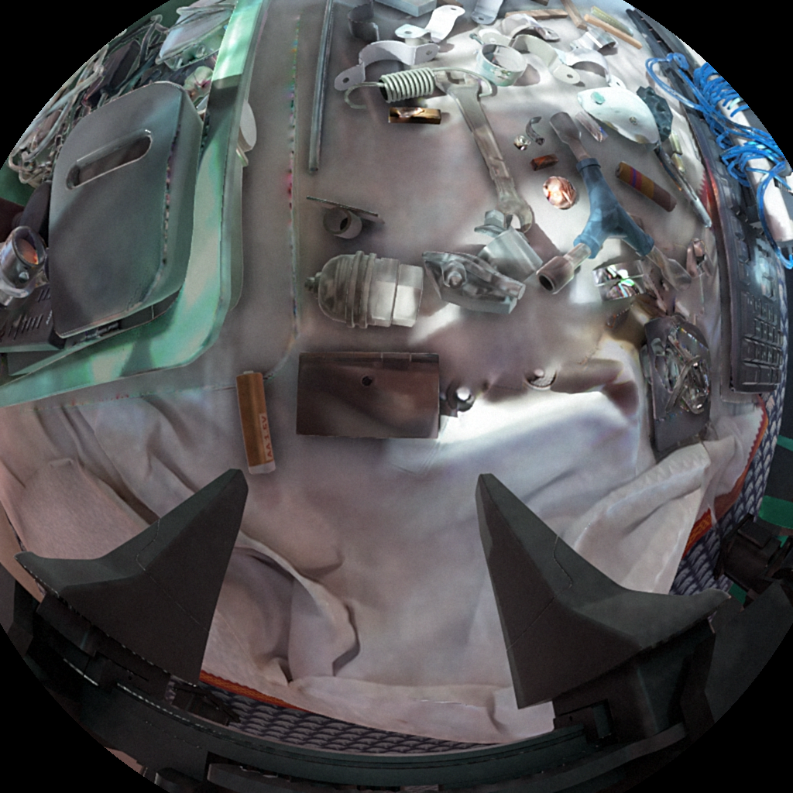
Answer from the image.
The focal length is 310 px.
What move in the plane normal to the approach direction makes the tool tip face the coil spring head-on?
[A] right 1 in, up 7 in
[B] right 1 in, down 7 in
[A] right 1 in, up 7 in
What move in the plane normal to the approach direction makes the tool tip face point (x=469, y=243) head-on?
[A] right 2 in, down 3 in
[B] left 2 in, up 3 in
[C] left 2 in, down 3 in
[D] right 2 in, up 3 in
[D] right 2 in, up 3 in
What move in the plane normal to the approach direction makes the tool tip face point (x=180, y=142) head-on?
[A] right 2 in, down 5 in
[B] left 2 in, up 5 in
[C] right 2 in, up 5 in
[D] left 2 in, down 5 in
[B] left 2 in, up 5 in
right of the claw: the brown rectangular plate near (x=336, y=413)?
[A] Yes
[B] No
[B] No
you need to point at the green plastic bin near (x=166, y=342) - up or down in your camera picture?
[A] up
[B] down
[A] up
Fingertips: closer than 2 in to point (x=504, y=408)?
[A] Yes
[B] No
[B] No
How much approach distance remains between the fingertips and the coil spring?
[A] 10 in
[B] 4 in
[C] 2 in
[B] 4 in
